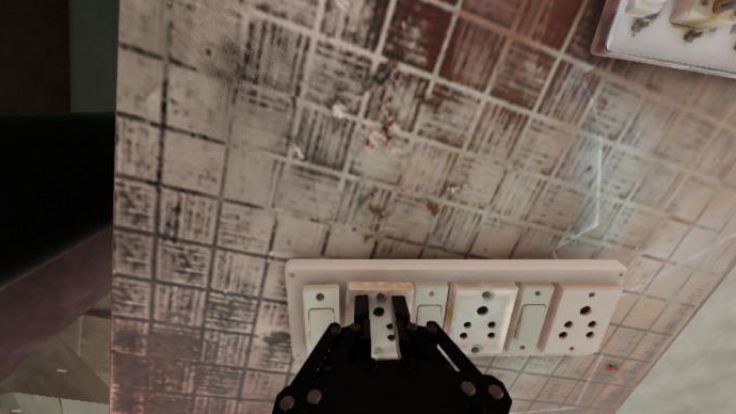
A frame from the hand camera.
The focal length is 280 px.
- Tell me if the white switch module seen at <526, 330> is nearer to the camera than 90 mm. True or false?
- false
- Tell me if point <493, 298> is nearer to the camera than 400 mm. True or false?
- true
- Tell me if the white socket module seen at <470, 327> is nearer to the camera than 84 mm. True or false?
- false
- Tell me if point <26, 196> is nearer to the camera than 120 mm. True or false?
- false
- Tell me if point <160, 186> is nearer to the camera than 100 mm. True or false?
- false
